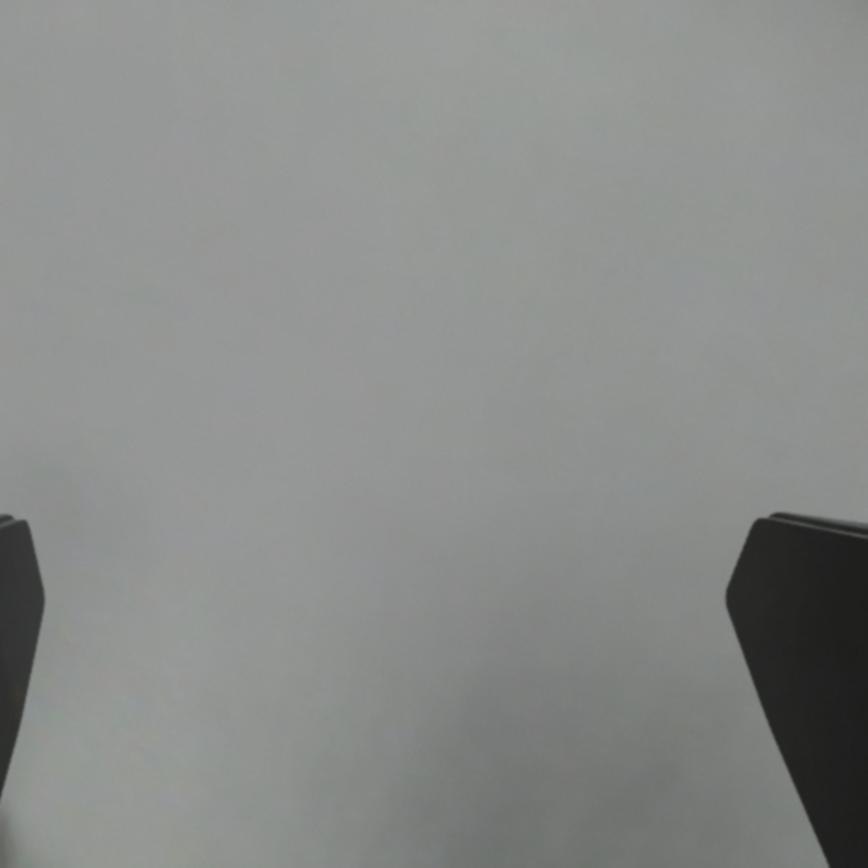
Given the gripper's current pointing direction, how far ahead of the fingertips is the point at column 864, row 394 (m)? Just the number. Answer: 0.171
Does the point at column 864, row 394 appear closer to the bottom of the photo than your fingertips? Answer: no
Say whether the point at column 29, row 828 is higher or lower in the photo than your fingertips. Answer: lower
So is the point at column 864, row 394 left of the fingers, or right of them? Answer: right
